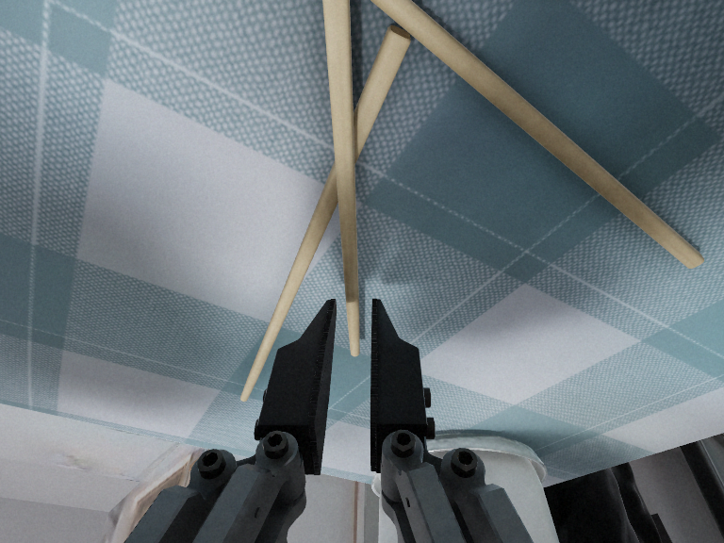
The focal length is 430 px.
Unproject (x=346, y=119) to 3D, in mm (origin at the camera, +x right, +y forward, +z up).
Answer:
(-4, 105, 37)

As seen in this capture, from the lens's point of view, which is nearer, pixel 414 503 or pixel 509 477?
pixel 414 503

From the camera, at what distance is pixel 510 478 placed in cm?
25.4

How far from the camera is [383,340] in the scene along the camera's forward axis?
0.411 feet

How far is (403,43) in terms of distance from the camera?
0.314 ft

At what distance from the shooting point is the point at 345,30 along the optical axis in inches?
3.55

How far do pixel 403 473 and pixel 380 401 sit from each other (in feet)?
0.075

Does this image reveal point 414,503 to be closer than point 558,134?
Yes

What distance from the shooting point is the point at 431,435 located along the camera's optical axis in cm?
10.8

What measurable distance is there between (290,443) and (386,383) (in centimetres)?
2.8

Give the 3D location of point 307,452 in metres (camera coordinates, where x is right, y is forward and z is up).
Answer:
(-0.013, 0.106, -0.045)

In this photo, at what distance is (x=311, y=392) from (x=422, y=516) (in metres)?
0.043

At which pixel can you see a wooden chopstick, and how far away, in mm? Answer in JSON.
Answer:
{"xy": [336, 24], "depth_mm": 89}

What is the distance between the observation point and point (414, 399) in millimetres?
106

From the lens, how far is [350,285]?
0.151m

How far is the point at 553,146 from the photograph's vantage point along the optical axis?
11.3 centimetres

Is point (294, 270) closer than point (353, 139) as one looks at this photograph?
No

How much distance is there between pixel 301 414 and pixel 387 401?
0.070ft
